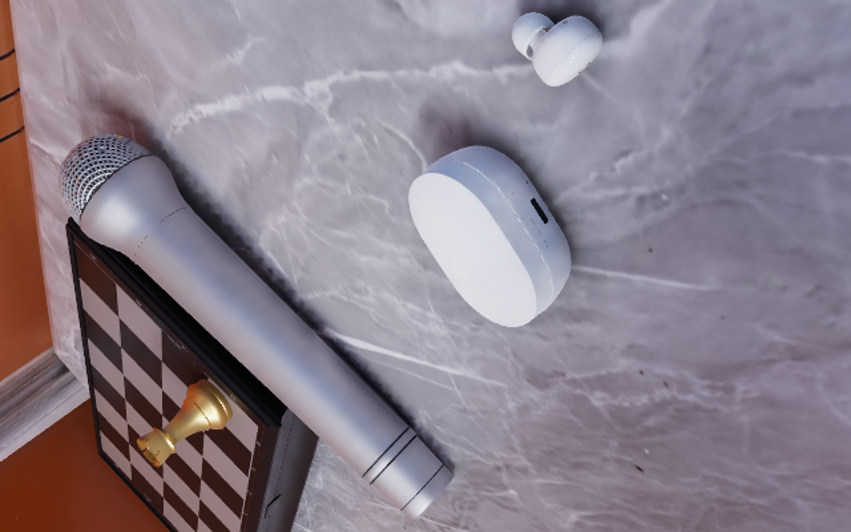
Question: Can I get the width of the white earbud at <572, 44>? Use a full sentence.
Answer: The physical width of the white earbud at <572, 44> comes out to 0.7 in.

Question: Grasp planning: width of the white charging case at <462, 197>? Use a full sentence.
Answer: The width of the white charging case at <462, 197> is 2.3 in.

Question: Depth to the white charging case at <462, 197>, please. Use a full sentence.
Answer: The camera depth at the white charging case at <462, 197> is 12.4 in.

